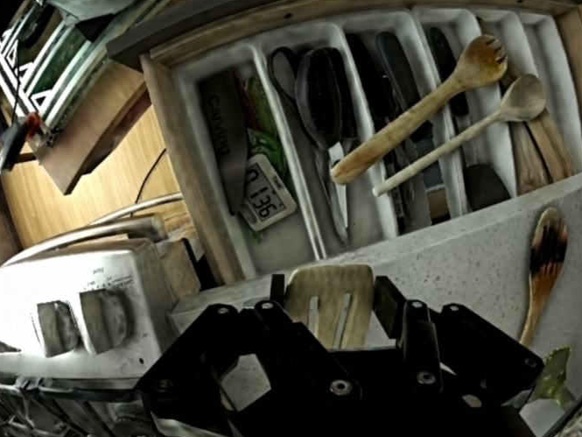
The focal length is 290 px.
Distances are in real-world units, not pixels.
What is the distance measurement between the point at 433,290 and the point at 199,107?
317 millimetres

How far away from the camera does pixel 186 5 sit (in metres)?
0.20

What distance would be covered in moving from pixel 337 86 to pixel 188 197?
193 millimetres

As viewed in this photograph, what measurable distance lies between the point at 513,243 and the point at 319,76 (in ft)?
0.83

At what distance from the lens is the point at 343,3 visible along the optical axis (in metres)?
0.24

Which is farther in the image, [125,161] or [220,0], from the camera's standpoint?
[125,161]

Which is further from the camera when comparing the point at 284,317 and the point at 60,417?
the point at 60,417

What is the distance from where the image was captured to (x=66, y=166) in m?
0.35

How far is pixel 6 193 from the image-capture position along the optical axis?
3.547 feet

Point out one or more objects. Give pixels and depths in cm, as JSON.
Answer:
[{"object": "stove knob", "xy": [109, 331], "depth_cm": 19.0}, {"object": "digital timer", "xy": [262, 180], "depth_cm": 32.7}, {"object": "black-handled utensil", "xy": [406, 88], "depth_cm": 27.9}, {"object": "wooden utensil", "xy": [480, 61], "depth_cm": 26.1}]

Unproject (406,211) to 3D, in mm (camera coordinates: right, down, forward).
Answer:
(151, -10, 358)

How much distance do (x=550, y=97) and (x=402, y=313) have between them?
48.7 cm

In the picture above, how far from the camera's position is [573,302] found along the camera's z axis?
0.733ft

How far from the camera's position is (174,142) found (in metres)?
0.26

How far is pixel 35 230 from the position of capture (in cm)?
113.5

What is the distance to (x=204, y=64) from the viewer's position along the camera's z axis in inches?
11.11

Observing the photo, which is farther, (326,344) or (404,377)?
(326,344)

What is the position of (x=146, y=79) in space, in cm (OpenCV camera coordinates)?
(-14.1, -13.9, 23.7)
